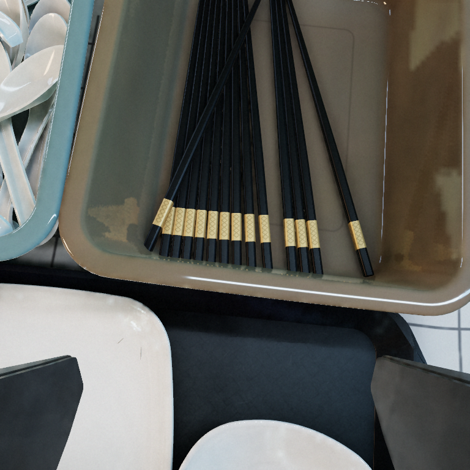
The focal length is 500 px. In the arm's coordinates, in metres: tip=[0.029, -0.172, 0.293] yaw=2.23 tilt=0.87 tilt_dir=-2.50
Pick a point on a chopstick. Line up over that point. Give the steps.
Chopstick: at (224, 150)
Going straight down, the gripper lands at: (227, 374)
Gap right in the image ≈ -0.002 m
Gap up in the image ≈ 0.157 m
Image right, in the arm's axes = (cos(yaw), sin(yaw)) = (cos(2.23), sin(2.23)) = (-0.612, 0.790)
Image up, in the arm's axes = (-sin(yaw), cos(yaw)) = (-0.790, -0.612)
Move = gap right · image right + gap up · image up = -0.002 · (-0.612, 0.790) + 0.157 · (-0.790, -0.612) = (-0.123, -0.098) m
Target = tip + move = (0.029, -0.172) + (-0.123, -0.098) = (-0.094, -0.270) m
Length of the move = √((-0.123)² + (-0.098)²) = 0.157 m
Lined up to begin with (within 0.02 m)? 0.157 ≥ 0.02, so no
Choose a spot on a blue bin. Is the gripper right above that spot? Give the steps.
Blue bin: at (41, 220)
Going straight down, the gripper lands at: (227, 374)
Gap right in the image ≈ -0.098 m
Gap up in the image ≈ 0.079 m
Image right, in the arm's axes = (cos(yaw), sin(yaw)) = (cos(2.23), sin(2.23)) = (-0.612, 0.790)
Image up, in the arm's axes = (-sin(yaw), cos(yaw)) = (-0.790, -0.612)
Move = gap right · image right + gap up · image up = -0.098 · (-0.612, 0.790) + 0.079 · (-0.790, -0.612) = (-0.002, -0.126) m
Target = tip + move = (0.029, -0.172) + (-0.002, -0.126) = (0.027, -0.298) m
Length of the move = √((-0.002)² + (-0.126)²) = 0.126 m
Lined up (within 0.02 m)? 0.126 ≥ 0.02, so no
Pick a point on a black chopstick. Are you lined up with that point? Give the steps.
Black chopstick: at (350, 206)
Going straight down, the gripper lands at: (227, 374)
Gap right in the image ≈ 0.087 m
Gap up in the image ≈ 0.114 m
Image right, in the arm's axes = (cos(yaw), sin(yaw)) = (cos(2.23), sin(2.23)) = (-0.612, 0.790)
Image up, in the arm's axes = (-sin(yaw), cos(yaw)) = (-0.790, -0.612)
Move = gap right · image right + gap up · image up = 0.087 · (-0.612, 0.790) + 0.114 · (-0.790, -0.612) = (-0.143, -0.001) m
Target = tip + move = (0.029, -0.172) + (-0.143, -0.001) = (-0.114, -0.173) m
Length of the move = √((-0.143)² + (-0.001)²) = 0.143 m
Lined up (within 0.02 m)? 0.143 ≥ 0.02, so no
